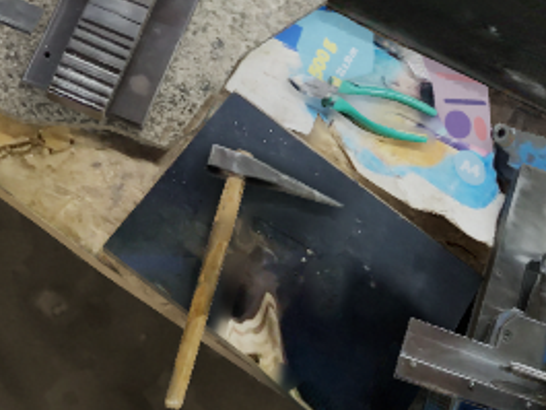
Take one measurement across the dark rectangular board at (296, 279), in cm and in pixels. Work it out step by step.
Real size ≈ 20.1 cm
Opposite edges: (239, 355), (366, 188)
Size in the image = √((366 - 239)² + (355 - 188)²) = 210 px
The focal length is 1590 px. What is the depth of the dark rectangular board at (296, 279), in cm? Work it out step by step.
Depth = focal length × real size / size in the image = 1590 × 20.1 / 210 = 152.2 cm
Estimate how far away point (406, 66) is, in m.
1.576
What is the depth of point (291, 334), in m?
1.458
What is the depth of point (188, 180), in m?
1.491
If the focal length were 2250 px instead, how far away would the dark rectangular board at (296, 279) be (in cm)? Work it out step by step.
Depth = focal length × real size / size in the image = 2250 × 20.1 / 210 = 215.4 cm
